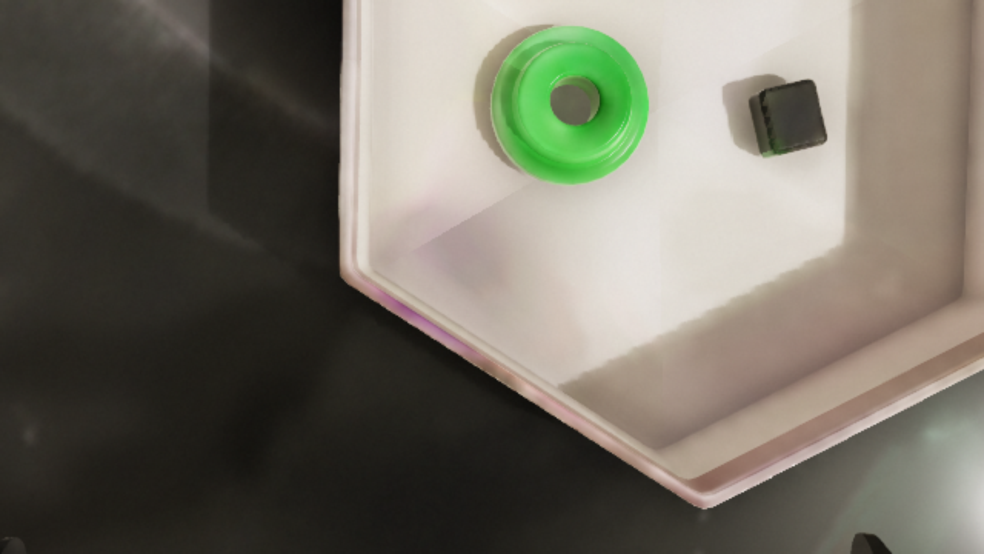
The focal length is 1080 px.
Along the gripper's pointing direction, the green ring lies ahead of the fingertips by 9 cm.
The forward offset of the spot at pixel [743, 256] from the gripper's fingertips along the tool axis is 9 cm.
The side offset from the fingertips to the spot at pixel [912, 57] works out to 10 cm right.
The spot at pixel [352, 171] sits 6 cm from the gripper's fingertips.
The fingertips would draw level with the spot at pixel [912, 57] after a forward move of 12 cm.
